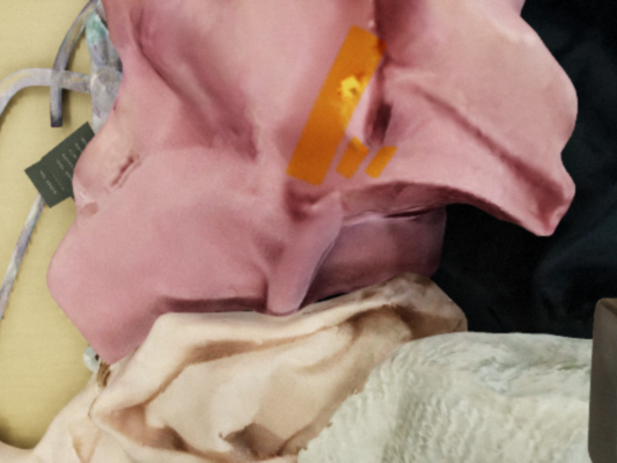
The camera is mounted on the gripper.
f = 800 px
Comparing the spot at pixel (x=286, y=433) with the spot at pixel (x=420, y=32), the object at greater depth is the spot at pixel (x=286, y=433).
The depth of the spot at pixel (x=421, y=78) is 22.8 cm.
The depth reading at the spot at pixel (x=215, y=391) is 27.2 cm.
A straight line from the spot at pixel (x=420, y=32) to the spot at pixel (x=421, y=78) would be 1.3 cm long.
